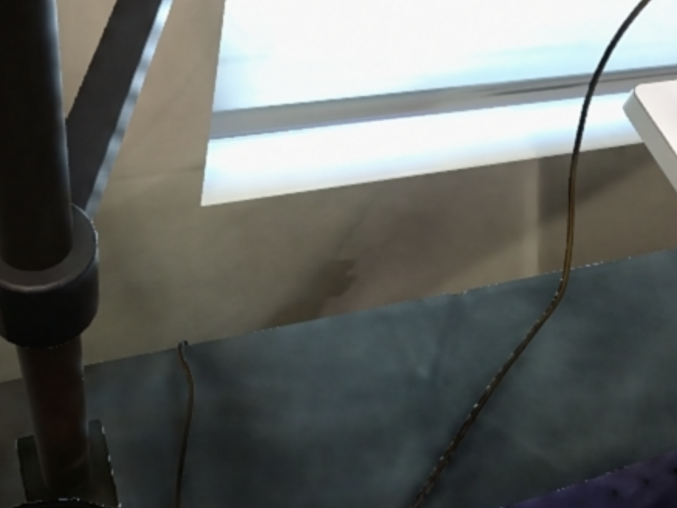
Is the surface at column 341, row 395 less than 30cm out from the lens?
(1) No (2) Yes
1
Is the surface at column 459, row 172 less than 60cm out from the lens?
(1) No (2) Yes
1
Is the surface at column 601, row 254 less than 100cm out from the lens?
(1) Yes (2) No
2
